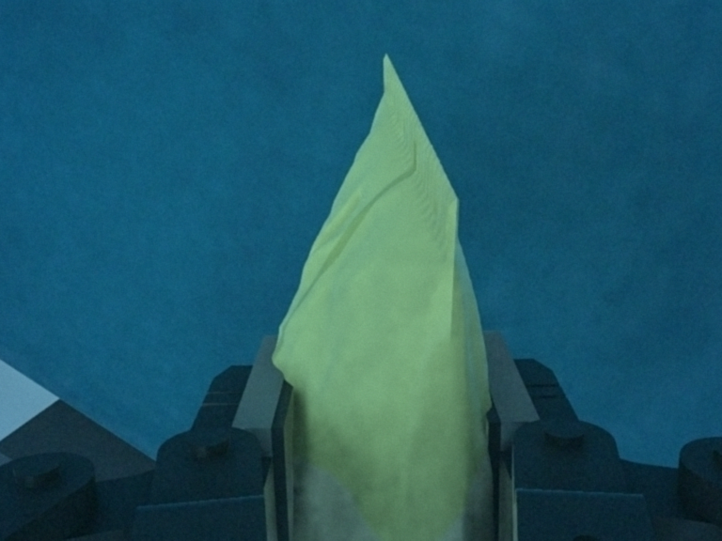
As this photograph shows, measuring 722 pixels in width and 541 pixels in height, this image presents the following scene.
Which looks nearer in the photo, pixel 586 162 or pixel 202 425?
pixel 202 425

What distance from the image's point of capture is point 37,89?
0.942ft

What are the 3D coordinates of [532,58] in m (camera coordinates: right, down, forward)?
(0.040, -0.049, 0.223)

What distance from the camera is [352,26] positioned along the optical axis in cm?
23.8

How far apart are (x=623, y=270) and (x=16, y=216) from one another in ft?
0.63

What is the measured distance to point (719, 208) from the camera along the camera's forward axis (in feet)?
0.71

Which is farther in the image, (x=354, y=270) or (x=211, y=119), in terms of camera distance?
(x=211, y=119)

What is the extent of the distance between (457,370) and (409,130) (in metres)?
0.04

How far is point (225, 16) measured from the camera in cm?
25.2

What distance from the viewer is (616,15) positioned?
211mm

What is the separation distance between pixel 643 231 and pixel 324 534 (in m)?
0.13

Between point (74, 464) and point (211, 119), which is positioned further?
point (211, 119)

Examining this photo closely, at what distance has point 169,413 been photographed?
0.32m

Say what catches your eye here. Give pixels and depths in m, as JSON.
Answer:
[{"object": "yellow snack bag", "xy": [394, 345], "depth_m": 0.107}]

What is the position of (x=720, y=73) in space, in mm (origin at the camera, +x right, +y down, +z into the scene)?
(78, -43, 207)

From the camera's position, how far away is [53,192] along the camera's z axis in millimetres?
300

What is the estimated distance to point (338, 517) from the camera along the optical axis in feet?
0.39

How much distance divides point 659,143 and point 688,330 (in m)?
0.05
